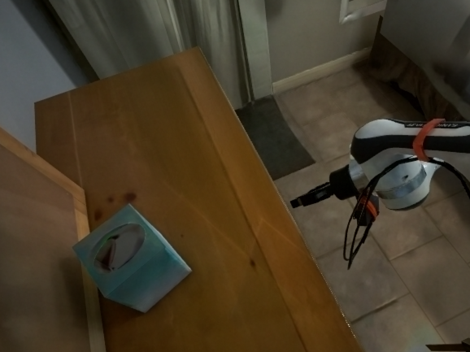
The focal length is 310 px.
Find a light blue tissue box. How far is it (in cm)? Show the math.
Pixel: (123, 263)
Endpoints: (99, 226), (160, 298)
Size in pixels = √((160 - 99)² + (298 - 226)²) = 94 px
Actual size ≈ 16.5 cm
Depth = focal length × actual size / size in pixels = 310 × 16.5 / 94 = 54.4 cm
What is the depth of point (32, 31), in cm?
109.1
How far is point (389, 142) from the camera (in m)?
0.509
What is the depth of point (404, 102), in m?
1.991
